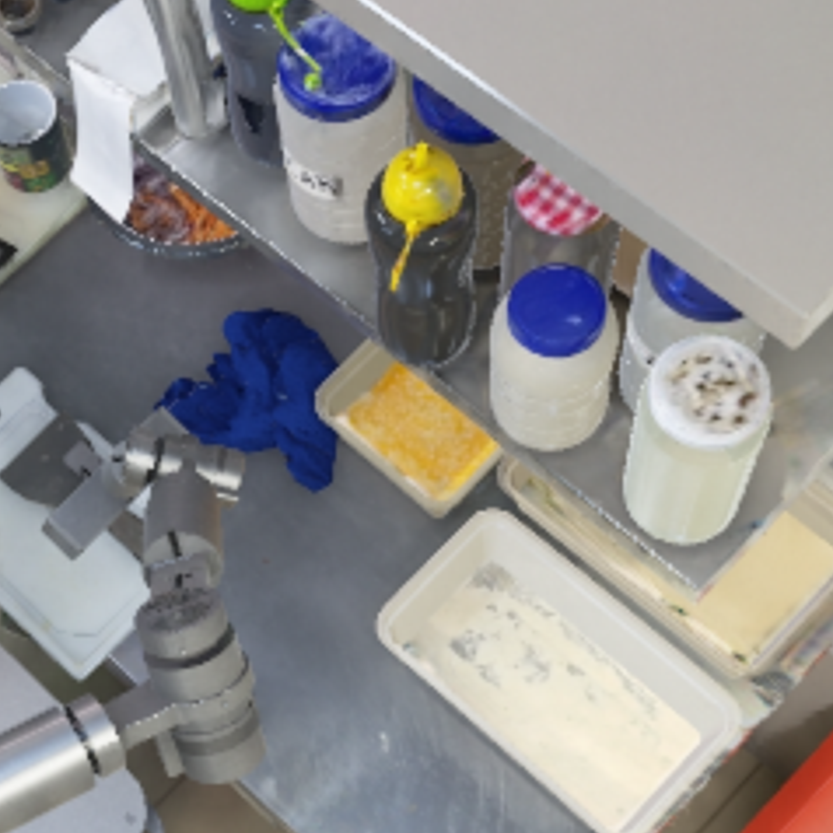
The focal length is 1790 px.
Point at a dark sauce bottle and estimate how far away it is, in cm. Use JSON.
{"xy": [435, 302], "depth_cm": 138.0}
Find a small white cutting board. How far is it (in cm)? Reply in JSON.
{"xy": [92, 628], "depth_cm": 180.3}
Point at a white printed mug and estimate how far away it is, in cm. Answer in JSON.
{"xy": [33, 124], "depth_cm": 199.2}
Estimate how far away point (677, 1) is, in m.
1.059
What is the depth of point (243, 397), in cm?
183.8
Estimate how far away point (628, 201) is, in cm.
102.8
